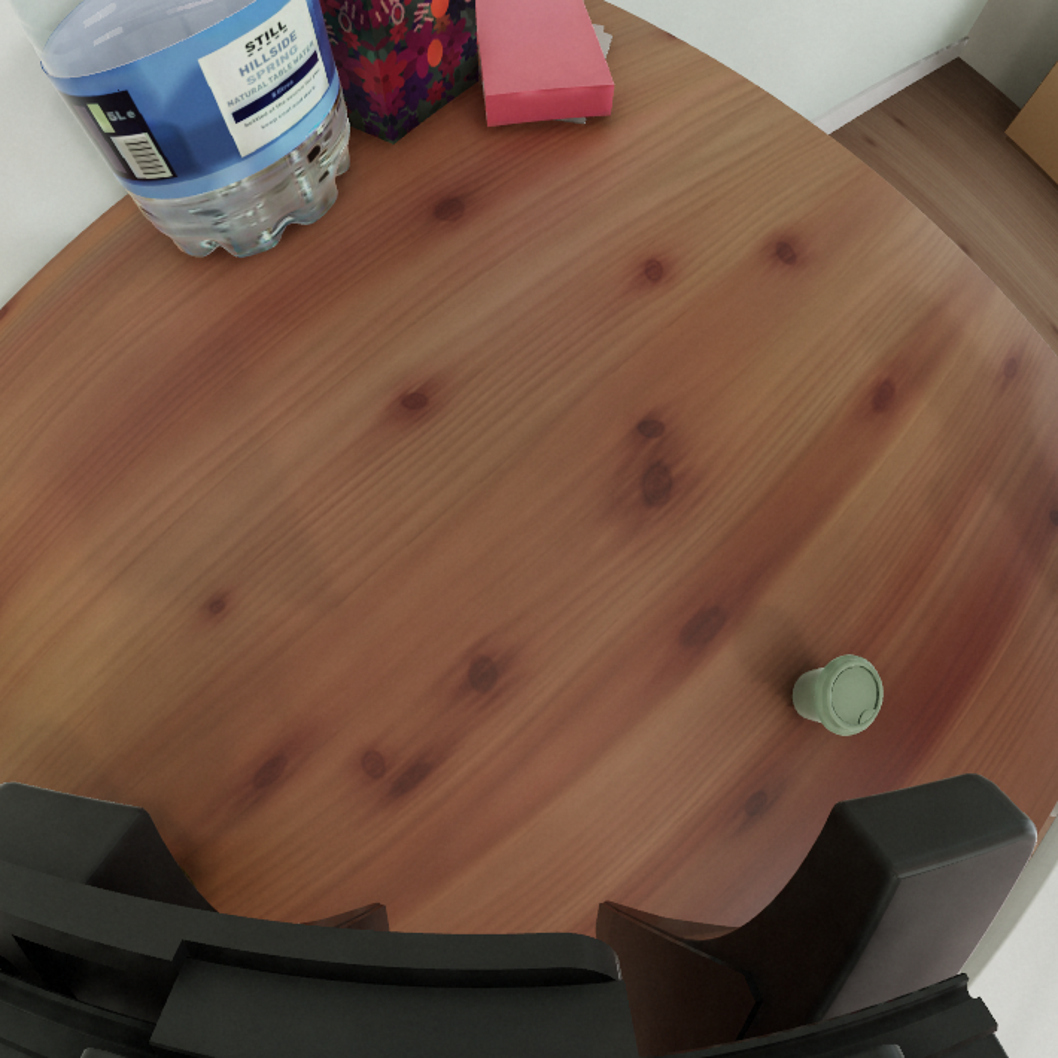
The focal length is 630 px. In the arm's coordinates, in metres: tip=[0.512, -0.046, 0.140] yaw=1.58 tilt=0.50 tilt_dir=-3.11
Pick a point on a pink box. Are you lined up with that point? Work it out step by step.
Pink box: pixel (526, 72)
Where the gripper would land: (495, 812)
Error right in the picture ≈ 0.029 m
Error up in the picture ≈ 0.432 m
Picture right, in the arm's axes = (cos(yaw), sin(yaw)) = (cos(1.58), sin(1.58)) = (-0.009, 1.000)
Picture up, in the arm's axes = (-sin(yaw), cos(yaw)) = (-1.000, -0.009)
Move = error right × picture right + error up × picture up = 0.029 × (-0.009, 1.000) + 0.432 × (-1.000, -0.009) = (-0.432, 0.025) m
New position = tip + move = (0.512, -0.046) + (-0.432, 0.025) = (0.080, -0.021) m
Length of the move = √((-0.432)² + 0.025²) = 0.433 m
Lined up (within 0.02 m)? 0.433 ≥ 0.02, so no
